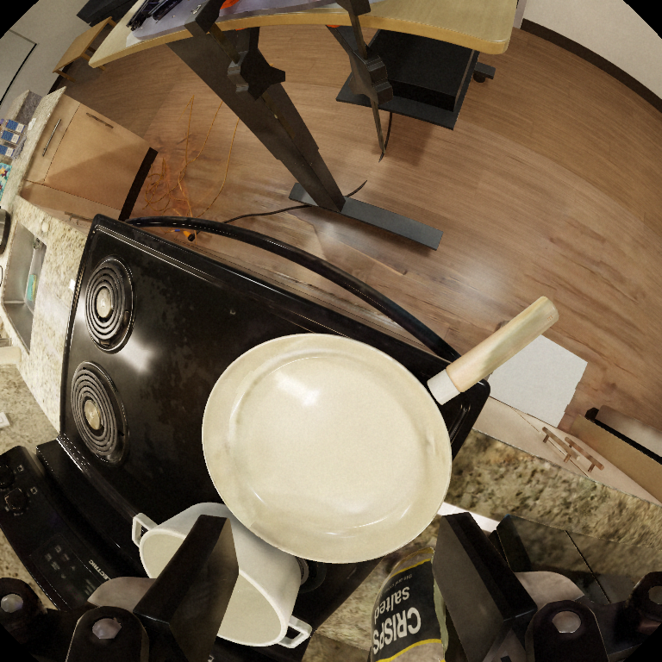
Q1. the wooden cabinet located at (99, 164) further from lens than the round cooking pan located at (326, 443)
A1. yes

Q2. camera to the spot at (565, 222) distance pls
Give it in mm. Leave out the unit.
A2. 1017

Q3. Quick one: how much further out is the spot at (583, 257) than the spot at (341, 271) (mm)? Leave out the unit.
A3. 582

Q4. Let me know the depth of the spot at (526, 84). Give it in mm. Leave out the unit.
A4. 992

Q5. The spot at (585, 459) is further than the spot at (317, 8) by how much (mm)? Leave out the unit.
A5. 417

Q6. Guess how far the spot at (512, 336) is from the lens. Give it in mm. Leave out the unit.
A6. 241

